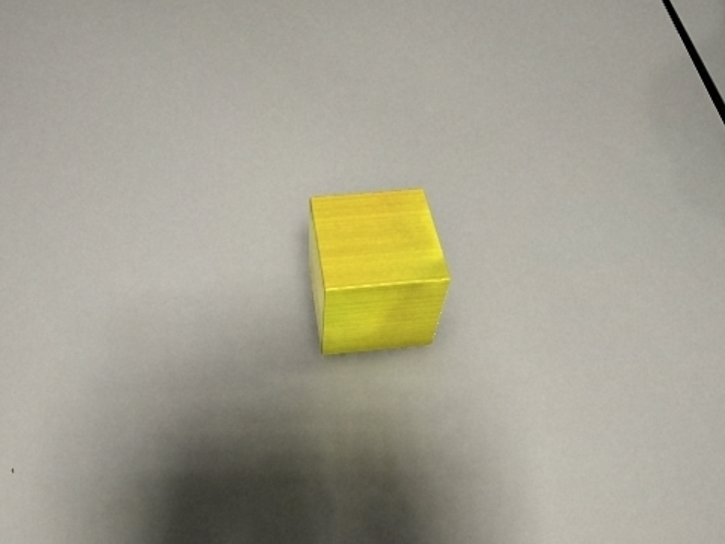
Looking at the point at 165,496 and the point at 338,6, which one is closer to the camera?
the point at 165,496

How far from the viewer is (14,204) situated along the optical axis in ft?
1.107

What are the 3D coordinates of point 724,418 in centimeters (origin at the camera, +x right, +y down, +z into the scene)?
(15.1, 6.1, 29.4)

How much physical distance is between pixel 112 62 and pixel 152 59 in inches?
1.01

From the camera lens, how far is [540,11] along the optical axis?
1.565 feet

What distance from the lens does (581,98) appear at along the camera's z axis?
1.376ft

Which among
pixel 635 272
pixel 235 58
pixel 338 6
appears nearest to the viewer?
pixel 635 272

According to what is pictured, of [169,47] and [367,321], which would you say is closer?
[367,321]

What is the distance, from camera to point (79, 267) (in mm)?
316

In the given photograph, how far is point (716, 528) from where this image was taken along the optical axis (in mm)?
265

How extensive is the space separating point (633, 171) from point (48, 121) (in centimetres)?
33.5

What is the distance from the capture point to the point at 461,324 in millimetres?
312

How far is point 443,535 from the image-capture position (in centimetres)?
25.5

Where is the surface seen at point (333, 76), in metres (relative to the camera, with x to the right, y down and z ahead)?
(-0.018, -0.124, 0.419)

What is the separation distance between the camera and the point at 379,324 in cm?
28.3

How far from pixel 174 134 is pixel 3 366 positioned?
16.1cm

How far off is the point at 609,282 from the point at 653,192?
2.88 inches

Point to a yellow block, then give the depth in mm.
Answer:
(368, 297), 265 mm
